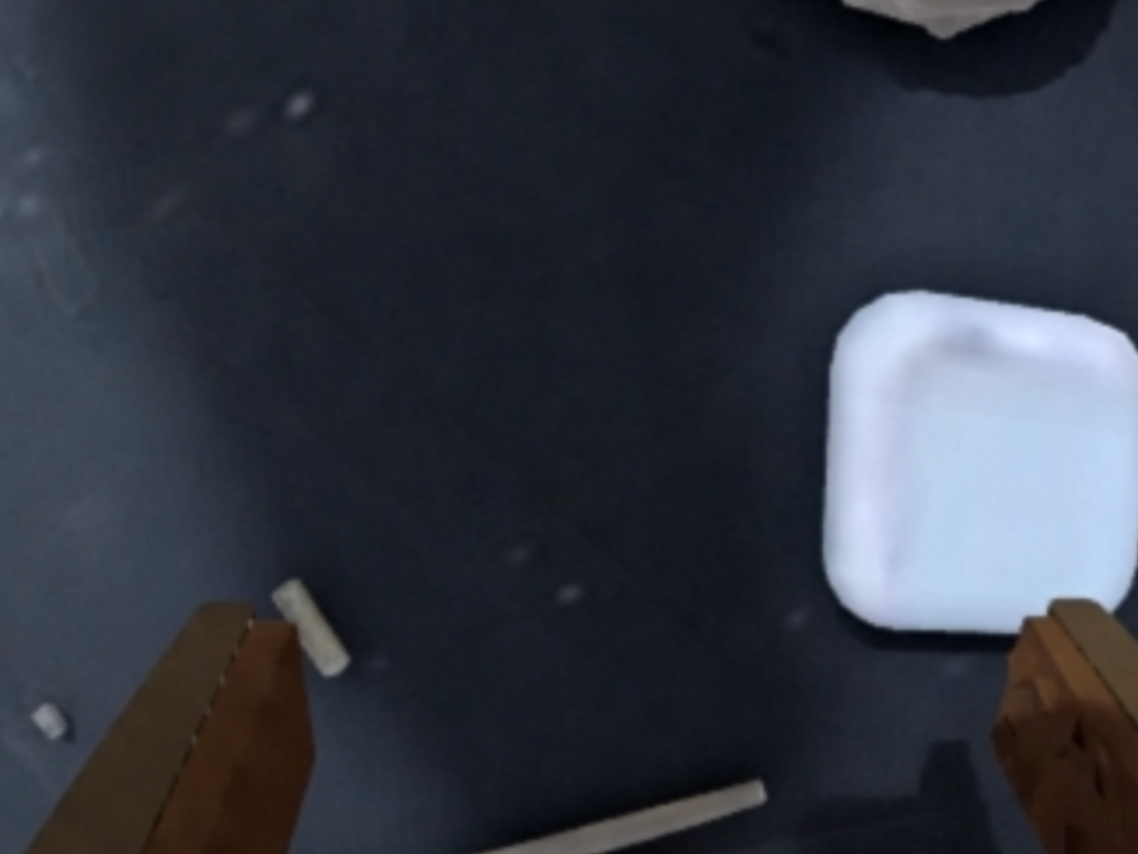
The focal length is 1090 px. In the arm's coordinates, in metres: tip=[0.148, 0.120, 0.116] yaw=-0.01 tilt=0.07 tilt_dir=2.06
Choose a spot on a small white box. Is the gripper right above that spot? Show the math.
Small white box: at (1003, 418)
Where the gripper would land: (631, 405)
Gap right in the picture ~ 0.047 m
Gap up in the picture ~ 0.004 m
Picture right, in the arm's axes = (cos(yaw), sin(yaw)) = (cos(-0.01), sin(-0.01)) = (1.000, -0.010)
Picture up, in the arm's axes = (-sin(yaw), cos(yaw)) = (0.010, 1.000)
Move = gap right * picture right + gap up * picture up = 0.047 * (1.000, -0.010) + 0.004 * (0.010, 1.000) = (0.047, 0.004) m
Target = tip + move = (0.148, 0.120) + (0.047, 0.004) = (0.195, 0.124) m
Length of the move = sqrt(0.047**2 + 0.004**2) = 0.047 m
Lined up (within 0.02 m)? 0.047 >= 0.02, so no
